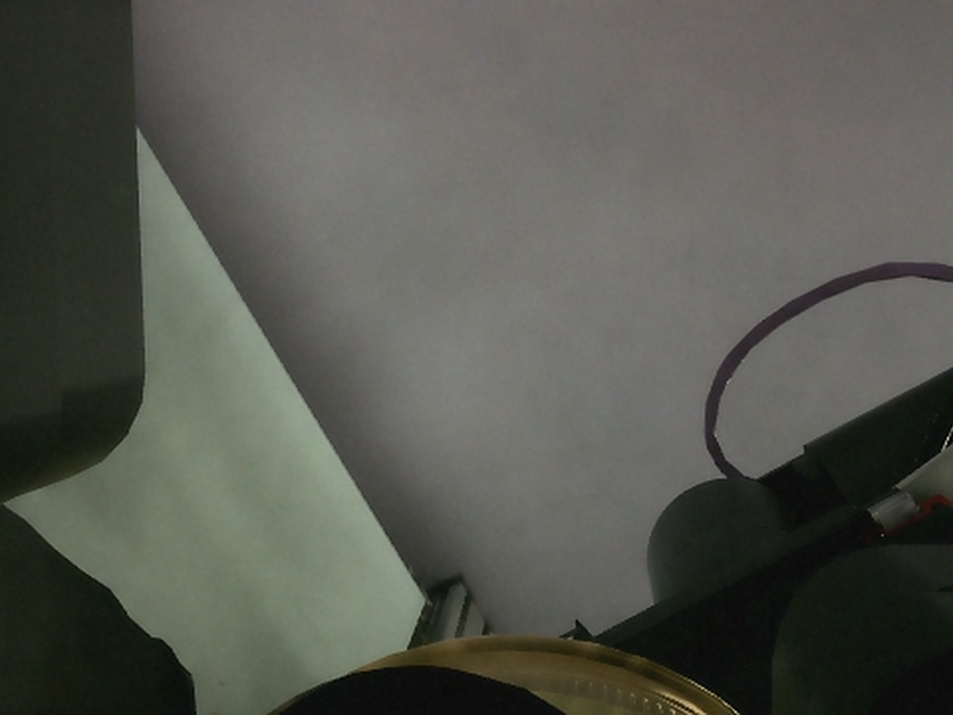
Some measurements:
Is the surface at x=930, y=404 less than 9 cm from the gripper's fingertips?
No.

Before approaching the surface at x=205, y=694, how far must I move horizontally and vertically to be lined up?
Left by 15.2 cm, down by 12.0 cm.

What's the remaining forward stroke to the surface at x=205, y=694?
26.0 cm.

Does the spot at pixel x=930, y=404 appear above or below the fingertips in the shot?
Above.

